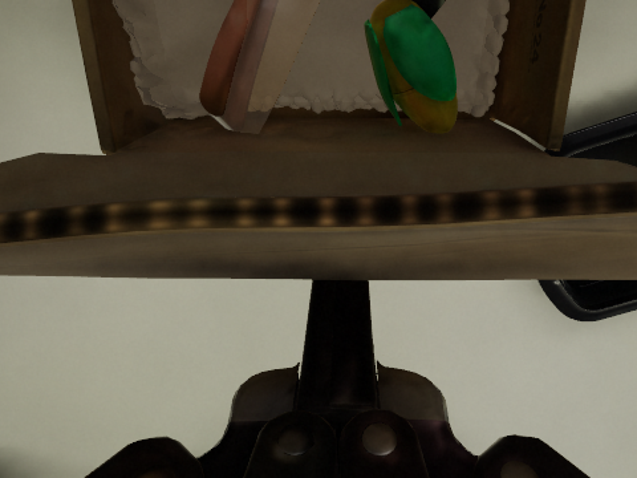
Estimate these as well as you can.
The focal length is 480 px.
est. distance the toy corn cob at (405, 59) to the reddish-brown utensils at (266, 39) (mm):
75
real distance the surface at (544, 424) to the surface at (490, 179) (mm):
363
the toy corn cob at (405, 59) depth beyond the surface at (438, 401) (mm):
182
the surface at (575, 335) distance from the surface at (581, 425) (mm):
105
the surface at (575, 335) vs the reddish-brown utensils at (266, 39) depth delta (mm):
152
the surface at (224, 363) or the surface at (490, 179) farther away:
surface at (224, 363)
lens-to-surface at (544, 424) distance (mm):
447
